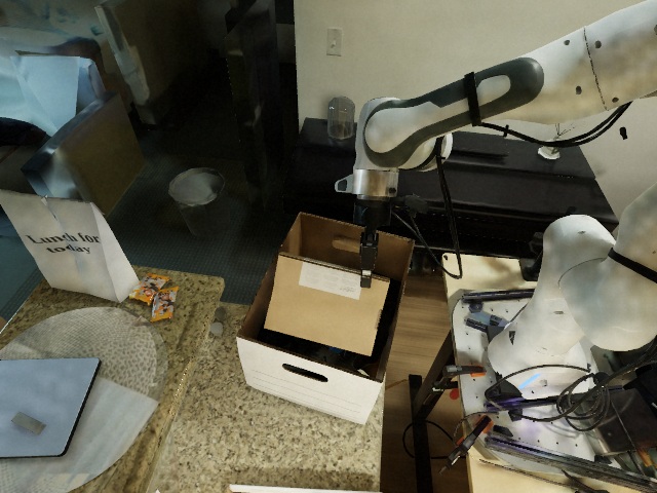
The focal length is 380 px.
Query: Is the small flat brown cardboard box located at (337, 315) or is the snack packet located at (161, 300) the farther one from the camera?
Result: The snack packet.
Query: I want to know how far the round woven placemat located at (118, 383) is from the white paper bag located at (81, 236).
Result: About 13.4 inches.
Query: If I'm looking through this camera, how far away is the surface at (231, 39)?
Result: About 69.9 inches.
Query: How far off is the surface at (414, 437) from whoever took this picture?
Result: About 62.7 inches.
Query: Depth to the white paper bag located at (81, 236), please.
Result: About 33.5 inches.
Query: The laptop located at (45, 399) — depth?
Result: About 31.2 inches.
Query: Which one's nearer, the small block located at (32, 427) or the surface at (362, 79)?
Result: The small block located at (32, 427).
Query: So how far is the small block located at (32, 427) from the laptop located at (45, 399)?
Result: About 2.5 inches.
